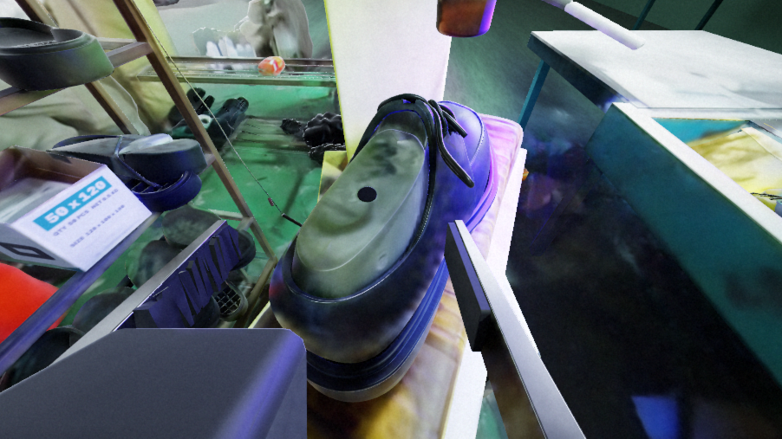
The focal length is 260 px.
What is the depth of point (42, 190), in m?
0.38
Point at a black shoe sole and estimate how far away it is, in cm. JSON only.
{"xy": [35, 51], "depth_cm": 26.0}
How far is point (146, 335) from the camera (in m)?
0.03
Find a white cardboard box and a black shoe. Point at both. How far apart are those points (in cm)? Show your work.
White cardboard box: at (81, 234), depth ≈ 34.9 cm
Black shoe: at (358, 280), depth ≈ 11.0 cm
Gap in the image plane ≈ 39.4 cm
Depth gap = 34.9 − 11.0 = 23.9 cm
Total distance = √(gap in the image plane² + depth gap²) = √(39.4² + 23.9²) = 46.1 cm
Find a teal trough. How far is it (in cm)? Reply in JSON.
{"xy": [764, 313], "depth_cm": 41.6}
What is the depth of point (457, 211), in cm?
18.0
